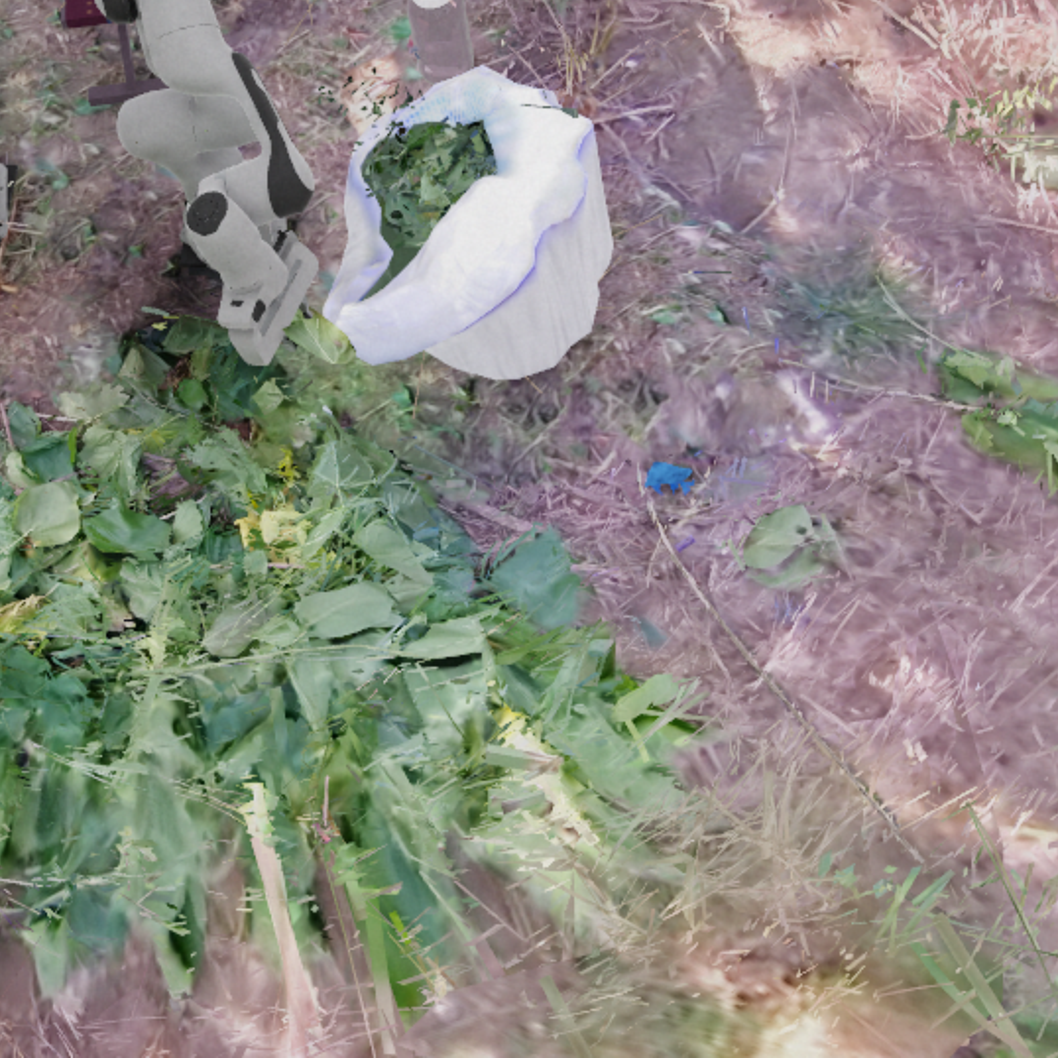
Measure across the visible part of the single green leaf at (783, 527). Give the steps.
Real span ≈ 12.9 cm
Opposite edges: (745, 562), (805, 507)
Span in pixels = √((805 - 745)² + (562 - 507)²) = 81 px
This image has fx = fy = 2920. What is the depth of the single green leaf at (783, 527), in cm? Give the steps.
Distance from the camera = focal length · real span / span in pixels = 2920 · 12.9 / 81 = 465.0 cm
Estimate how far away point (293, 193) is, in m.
4.286
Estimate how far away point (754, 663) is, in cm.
449.4
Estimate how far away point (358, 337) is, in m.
4.542
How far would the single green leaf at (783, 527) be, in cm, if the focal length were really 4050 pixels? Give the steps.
Distance from the camera = focal length · real span / span in pixels = 4050 · 12.9 / 81 = 645.0 cm
